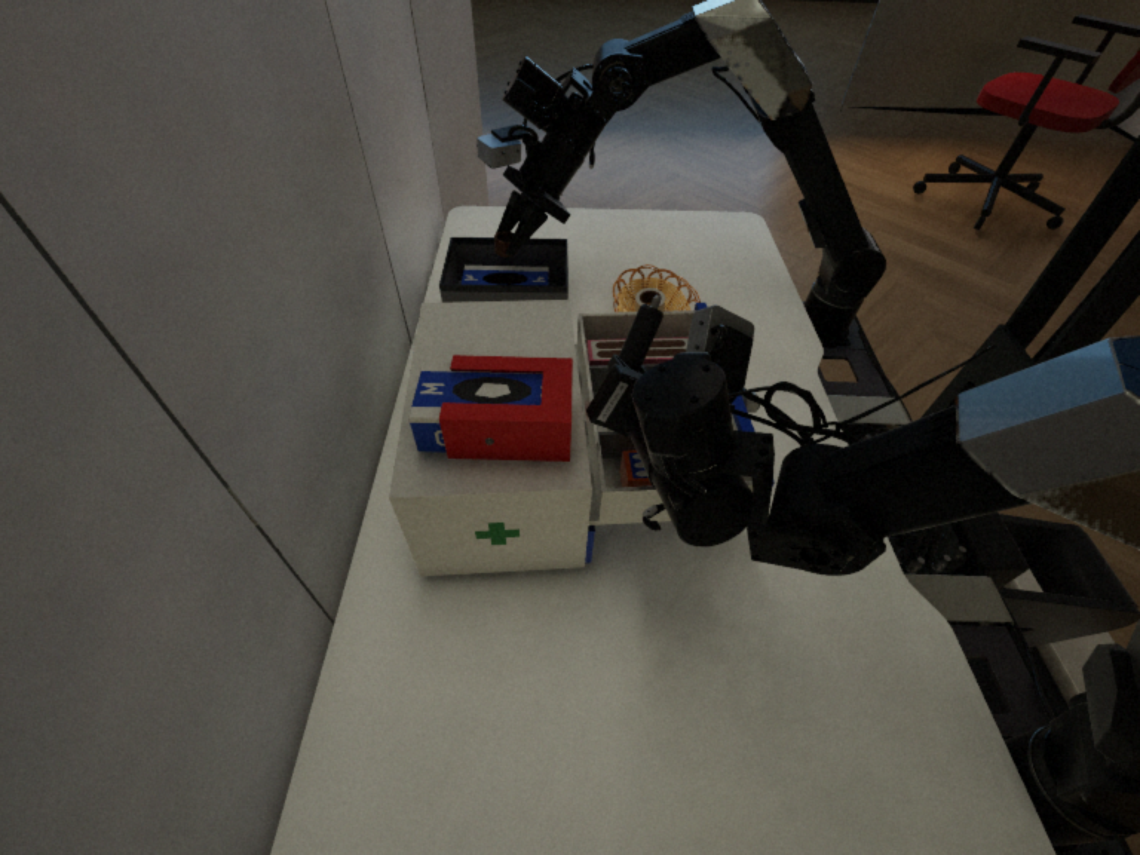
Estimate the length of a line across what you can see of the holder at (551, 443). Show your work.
Physical span: about 10.4 cm
Edges: (442, 406), (571, 409)
Span in pixels = sqrt((571 - 442)^2 + (409 - 406)^2) = 129 px
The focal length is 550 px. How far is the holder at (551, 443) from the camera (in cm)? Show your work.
Distance from the camera = focal length * physical span / span in pixels = 550 * 10.4 / 129 = 44.3 cm
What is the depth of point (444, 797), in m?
0.44
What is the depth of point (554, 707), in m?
0.48
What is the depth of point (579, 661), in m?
0.51
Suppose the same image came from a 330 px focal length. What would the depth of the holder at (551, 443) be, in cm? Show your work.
Distance from the camera = focal length * physical span / span in pixels = 330 * 10.4 / 129 = 26.6 cm
